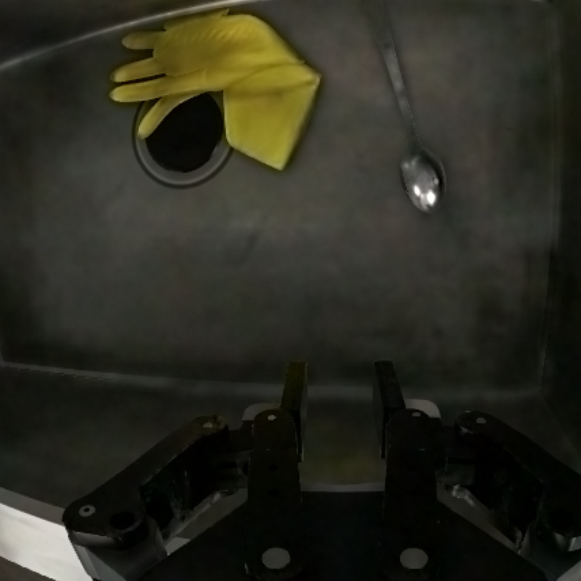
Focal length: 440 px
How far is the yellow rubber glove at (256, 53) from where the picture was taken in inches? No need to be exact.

14 inches

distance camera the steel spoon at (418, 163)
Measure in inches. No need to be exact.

14 inches

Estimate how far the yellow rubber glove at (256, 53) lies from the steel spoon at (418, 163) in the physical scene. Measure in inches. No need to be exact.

7 inches

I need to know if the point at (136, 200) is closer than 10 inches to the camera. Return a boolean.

False

